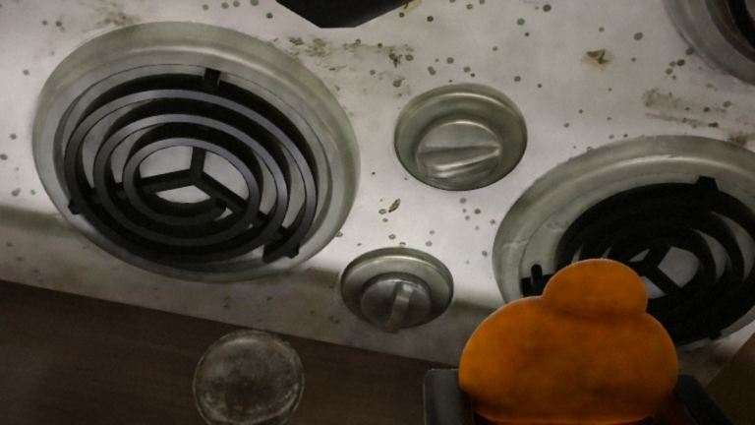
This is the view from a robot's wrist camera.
the hanging oval utensil at (256, 386) ↔ the hob knob at (474, 158) distance: 5in
lens-to-hanging oval utensil distance: 14in
